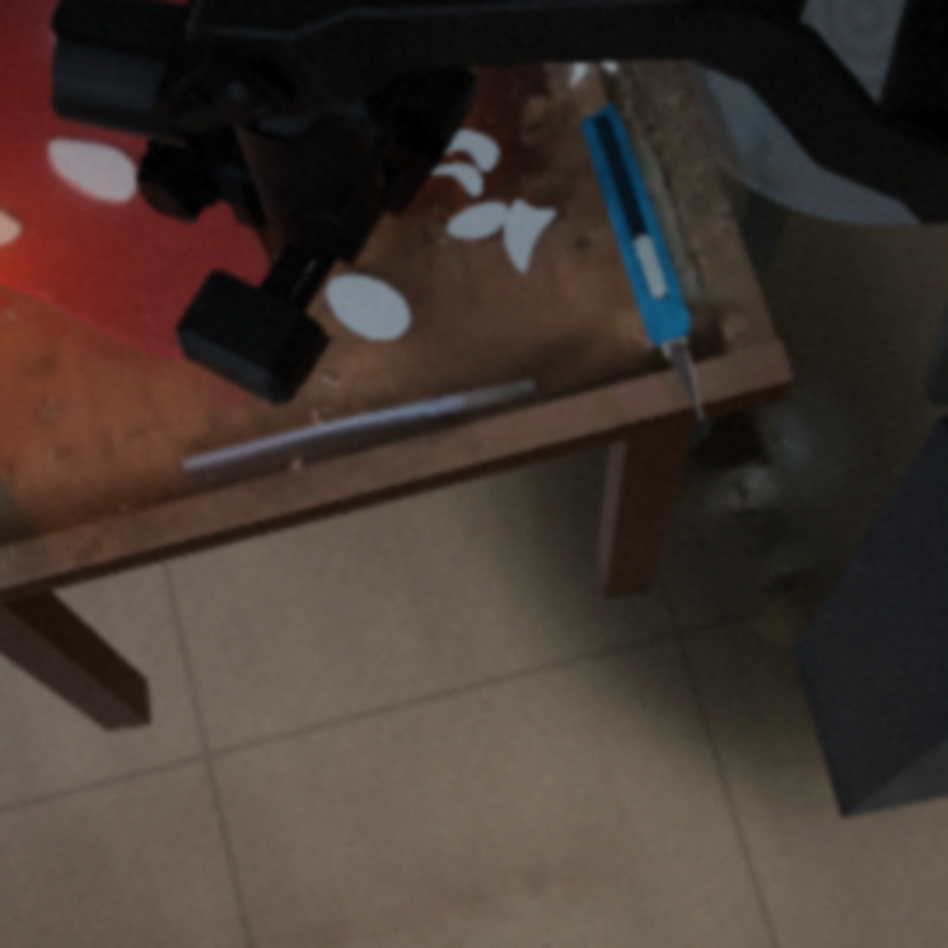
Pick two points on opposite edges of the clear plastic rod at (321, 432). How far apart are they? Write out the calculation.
Actual size: about 19.2 cm
Endpoints: (182, 464), (534, 385)
Size in the image = sqrt((534 - 182)^2 + (464 - 385)^2) = 361 px
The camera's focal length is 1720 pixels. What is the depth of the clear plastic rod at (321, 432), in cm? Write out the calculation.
Distance from the camera = focal length * actual size / size in the image = 1720 * 19.2 / 361 = 91.5 cm
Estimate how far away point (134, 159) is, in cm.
97.4
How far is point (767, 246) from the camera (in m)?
1.158
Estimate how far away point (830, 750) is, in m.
1.346
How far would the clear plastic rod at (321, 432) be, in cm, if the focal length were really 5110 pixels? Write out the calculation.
Distance from the camera = focal length * actual size / size in the image = 5110 * 19.2 / 361 = 271.8 cm
